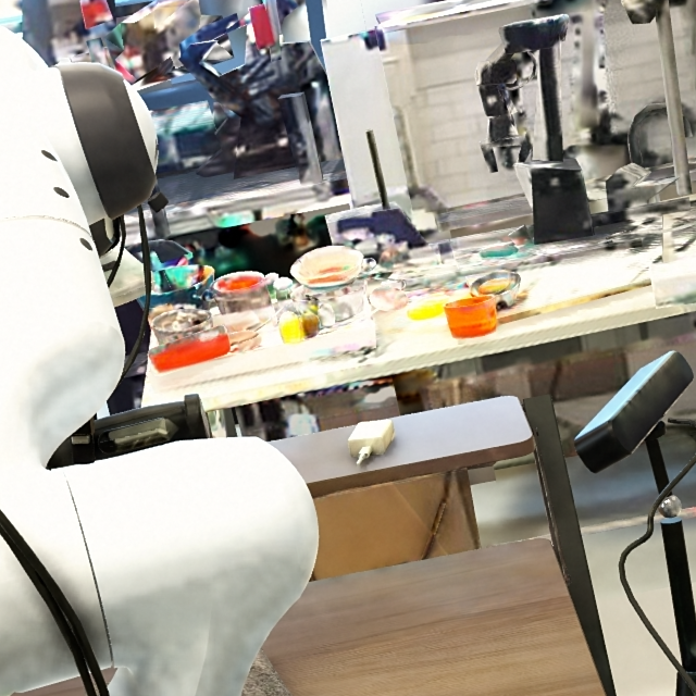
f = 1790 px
Is the spot at 561,617 less than 4 meters from the camera?
[a] Yes
[b] No
=> a
the white charger @ 361,436 further than 3.4 meters from cam
[a] Yes
[b] No
=> b
What's the as-the-crow-flies distance from the spot at 66,221 to the spot at 101,183?
[a] 0.12 meters
[b] 0.07 meters
=> a
Given the spot at 389,645 and the spot at 169,542, return the one closer to the camera.
[a] the spot at 389,645
[b] the spot at 169,542
=> b
Which is further into the scene, the spot at 549,510 or the spot at 66,221?
[a] the spot at 549,510
[b] the spot at 66,221
=> a
What distance is the spot at 420,558 from the camera at?
[a] 0.91 meters
[b] 3.15 meters
[c] 1.38 meters
[d] 2.08 meters
=> b
I'd like the distance from the camera to the spot at 101,183.
[a] 1.14 meters
[b] 0.66 meters
=> a
